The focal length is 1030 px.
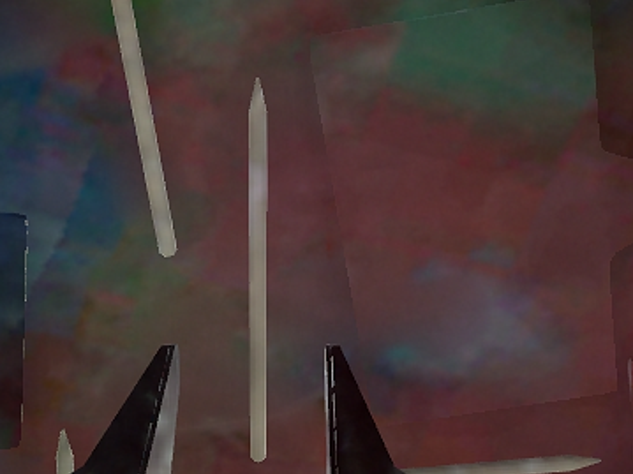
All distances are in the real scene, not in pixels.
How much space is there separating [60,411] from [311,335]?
0.041 meters

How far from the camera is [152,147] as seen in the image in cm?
14.4

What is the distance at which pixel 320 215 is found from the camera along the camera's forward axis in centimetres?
15.1

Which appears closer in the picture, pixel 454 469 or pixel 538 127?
pixel 538 127

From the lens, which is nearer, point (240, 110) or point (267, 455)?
point (240, 110)

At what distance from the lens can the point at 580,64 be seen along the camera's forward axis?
0.461 ft

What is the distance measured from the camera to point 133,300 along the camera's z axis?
158mm

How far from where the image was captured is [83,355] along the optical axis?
0.161 m

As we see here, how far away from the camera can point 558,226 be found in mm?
149

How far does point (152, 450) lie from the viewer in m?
0.117

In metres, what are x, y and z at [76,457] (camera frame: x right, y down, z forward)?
(-0.039, 0.036, 0.166)

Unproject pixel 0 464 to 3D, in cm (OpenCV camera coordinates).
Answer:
(-5.1, 3.7, 16.6)

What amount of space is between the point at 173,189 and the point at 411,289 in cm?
3.8

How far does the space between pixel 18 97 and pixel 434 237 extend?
63mm

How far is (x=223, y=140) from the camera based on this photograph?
0.487 ft

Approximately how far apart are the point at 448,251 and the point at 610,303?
0.026 m

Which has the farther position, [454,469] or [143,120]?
[454,469]

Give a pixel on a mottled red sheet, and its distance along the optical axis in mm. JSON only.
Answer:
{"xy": [494, 155], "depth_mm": 145}
